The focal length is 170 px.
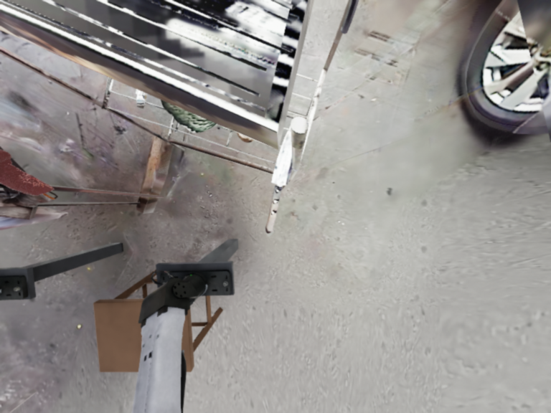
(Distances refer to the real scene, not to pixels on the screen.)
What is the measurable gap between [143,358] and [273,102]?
1.434 ft

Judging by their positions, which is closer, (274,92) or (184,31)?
(274,92)

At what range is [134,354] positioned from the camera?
23.75 inches

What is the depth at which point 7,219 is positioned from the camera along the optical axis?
0.470m

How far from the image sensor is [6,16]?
0.546 ft

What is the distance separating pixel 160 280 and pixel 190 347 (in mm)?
301

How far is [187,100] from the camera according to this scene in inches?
7.11

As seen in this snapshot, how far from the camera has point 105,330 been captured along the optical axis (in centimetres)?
60.3

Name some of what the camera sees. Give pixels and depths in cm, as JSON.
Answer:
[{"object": "knife", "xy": [279, 179], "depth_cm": 44.4}, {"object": "dark red cloth", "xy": [7, 170], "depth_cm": 35.2}, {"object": "grill grate", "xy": [260, 108], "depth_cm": 15.7}]

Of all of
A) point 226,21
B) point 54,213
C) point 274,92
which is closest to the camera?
point 274,92

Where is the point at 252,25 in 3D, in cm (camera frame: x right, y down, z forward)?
(-2.4, -18.8, 17.7)

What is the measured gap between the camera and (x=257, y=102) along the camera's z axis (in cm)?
18.0

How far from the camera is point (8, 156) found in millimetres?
348

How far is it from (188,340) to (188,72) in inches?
30.16

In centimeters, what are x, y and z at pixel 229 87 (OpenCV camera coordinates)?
(-4.9, -12.6, 18.1)

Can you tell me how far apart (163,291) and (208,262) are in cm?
14.6

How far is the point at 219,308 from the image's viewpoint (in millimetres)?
893

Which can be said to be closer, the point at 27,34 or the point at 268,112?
the point at 268,112
